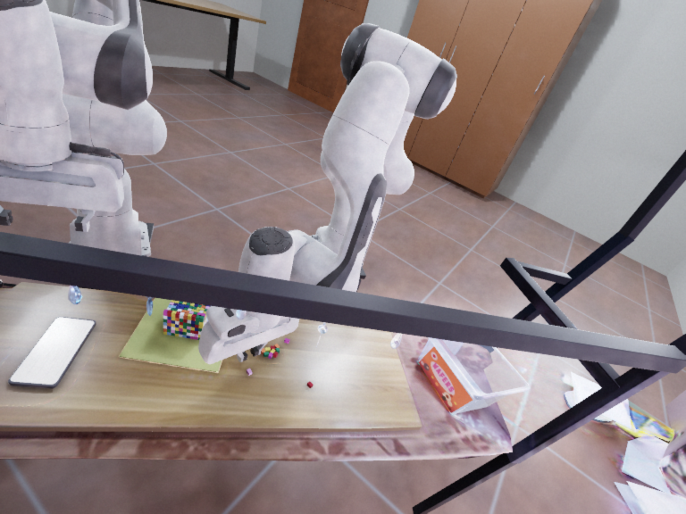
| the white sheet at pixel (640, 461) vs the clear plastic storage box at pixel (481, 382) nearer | clear plastic storage box |
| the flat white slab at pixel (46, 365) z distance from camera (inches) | 25.7 |
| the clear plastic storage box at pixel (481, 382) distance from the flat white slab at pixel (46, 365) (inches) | 36.5 |
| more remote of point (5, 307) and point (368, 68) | point (5, 307) |
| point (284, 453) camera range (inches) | 26.1 |
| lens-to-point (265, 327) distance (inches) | 25.6 |
